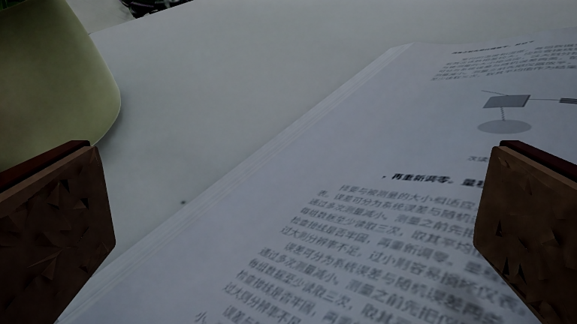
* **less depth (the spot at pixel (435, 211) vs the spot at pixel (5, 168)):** The spot at pixel (435, 211).
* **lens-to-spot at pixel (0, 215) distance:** 4 centimetres.
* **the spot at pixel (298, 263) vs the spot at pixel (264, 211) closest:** The spot at pixel (298, 263).
